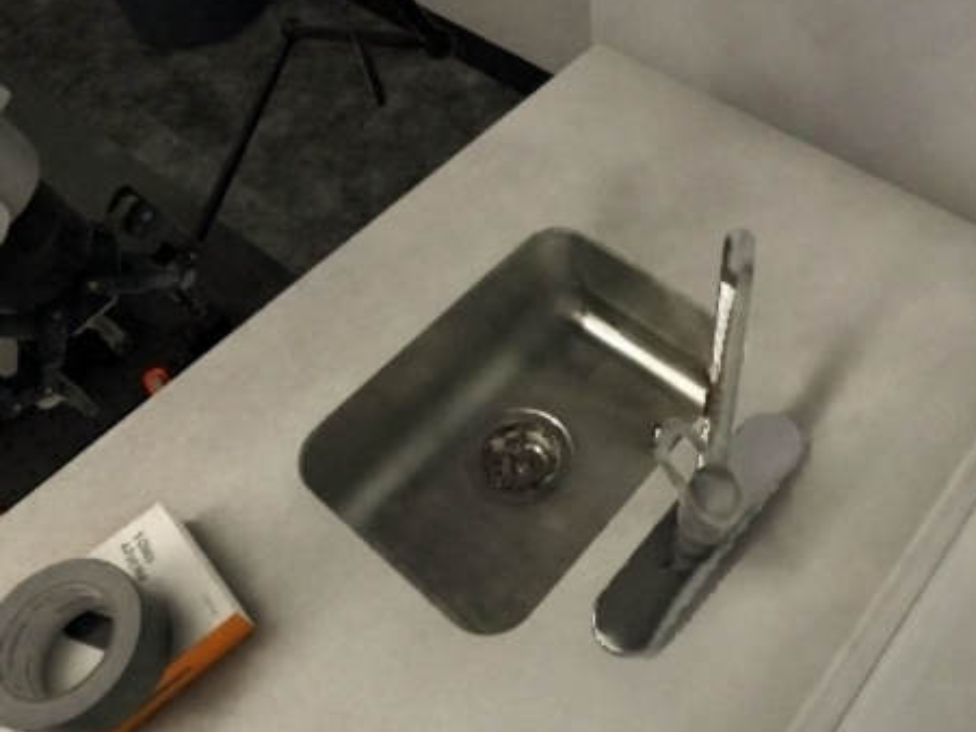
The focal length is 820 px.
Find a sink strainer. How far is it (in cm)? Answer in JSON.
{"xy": [511, 449], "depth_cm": 93.9}
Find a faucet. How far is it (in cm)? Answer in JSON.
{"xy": [754, 449], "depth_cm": 70.7}
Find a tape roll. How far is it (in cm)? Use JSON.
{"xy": [22, 639], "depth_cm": 59.3}
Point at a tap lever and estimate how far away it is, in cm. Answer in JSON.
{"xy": [708, 488], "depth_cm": 59.1}
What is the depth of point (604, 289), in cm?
94.1
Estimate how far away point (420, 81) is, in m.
2.375
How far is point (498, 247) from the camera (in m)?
0.869
